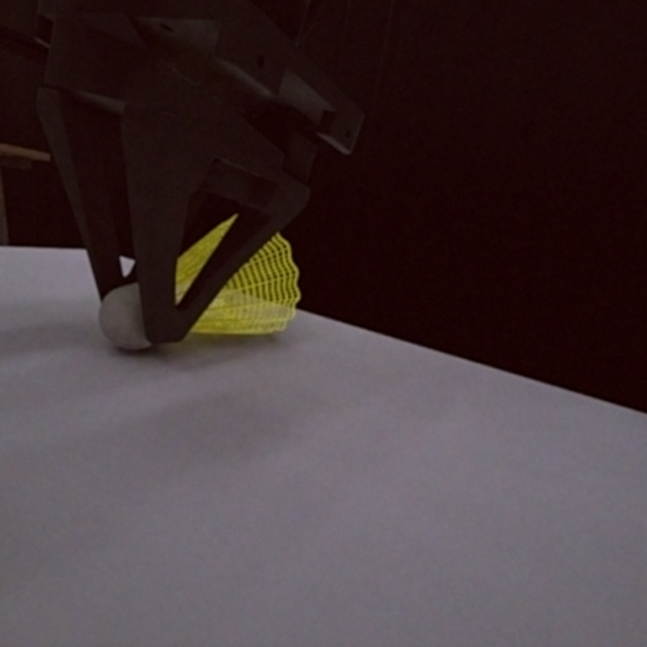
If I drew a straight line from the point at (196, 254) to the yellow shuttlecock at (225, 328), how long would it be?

About 3.5 cm

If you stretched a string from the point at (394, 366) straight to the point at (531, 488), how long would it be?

About 8.9 cm

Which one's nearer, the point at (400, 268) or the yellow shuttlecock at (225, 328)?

The yellow shuttlecock at (225, 328)

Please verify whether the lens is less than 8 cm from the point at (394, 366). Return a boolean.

False

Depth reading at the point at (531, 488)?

About 10.6 cm

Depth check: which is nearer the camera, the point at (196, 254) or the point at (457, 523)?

The point at (457, 523)

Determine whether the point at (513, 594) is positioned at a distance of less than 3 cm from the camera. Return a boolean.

False

